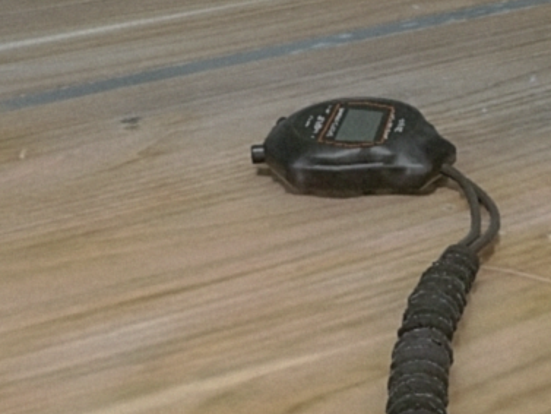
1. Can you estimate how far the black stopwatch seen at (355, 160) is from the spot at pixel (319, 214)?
Roughly 0.9 in
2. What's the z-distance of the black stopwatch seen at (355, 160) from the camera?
Roughly 12.6 in
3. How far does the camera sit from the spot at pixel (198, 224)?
Roughly 12.5 in
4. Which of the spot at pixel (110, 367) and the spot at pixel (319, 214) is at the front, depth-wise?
The spot at pixel (110, 367)
